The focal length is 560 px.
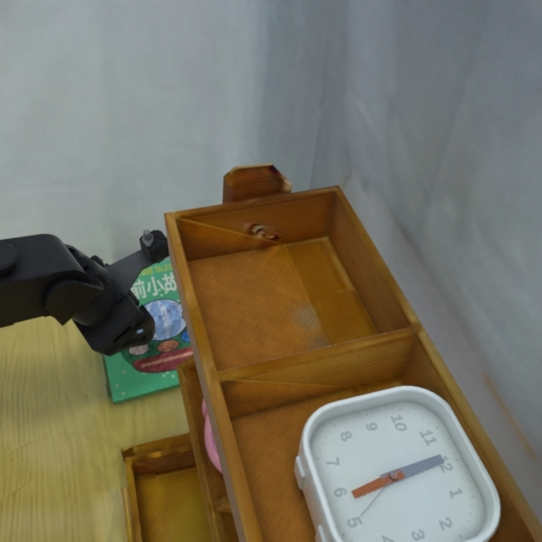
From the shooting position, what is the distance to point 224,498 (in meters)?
0.441

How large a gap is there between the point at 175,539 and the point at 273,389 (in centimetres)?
38.0

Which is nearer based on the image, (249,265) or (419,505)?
(419,505)

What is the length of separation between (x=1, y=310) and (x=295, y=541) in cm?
35.0

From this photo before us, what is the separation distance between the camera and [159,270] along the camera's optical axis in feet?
2.847

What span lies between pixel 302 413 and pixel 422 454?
75 millimetres

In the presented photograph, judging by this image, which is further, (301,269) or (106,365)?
(106,365)

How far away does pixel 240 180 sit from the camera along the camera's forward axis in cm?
39.2

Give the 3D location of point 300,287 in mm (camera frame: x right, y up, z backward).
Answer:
(22, -12, -407)

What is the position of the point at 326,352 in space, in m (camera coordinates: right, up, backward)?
(0.031, -0.046, -0.319)

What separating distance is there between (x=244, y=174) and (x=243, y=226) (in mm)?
39

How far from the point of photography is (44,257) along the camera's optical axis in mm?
529

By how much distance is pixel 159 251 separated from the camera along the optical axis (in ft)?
2.039

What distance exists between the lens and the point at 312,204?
0.413 m

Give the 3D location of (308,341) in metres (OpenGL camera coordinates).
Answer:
(0.025, -0.047, -0.376)

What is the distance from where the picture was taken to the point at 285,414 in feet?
1.114

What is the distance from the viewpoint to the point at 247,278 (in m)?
0.412

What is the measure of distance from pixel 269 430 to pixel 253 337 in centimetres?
6.7

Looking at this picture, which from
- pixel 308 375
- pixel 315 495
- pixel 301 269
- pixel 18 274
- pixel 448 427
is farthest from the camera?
pixel 18 274

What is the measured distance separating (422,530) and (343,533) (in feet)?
0.125

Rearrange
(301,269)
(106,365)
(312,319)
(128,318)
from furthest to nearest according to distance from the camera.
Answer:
(106,365), (128,318), (301,269), (312,319)

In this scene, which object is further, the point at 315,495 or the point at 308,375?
the point at 308,375

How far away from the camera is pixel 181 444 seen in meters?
0.657
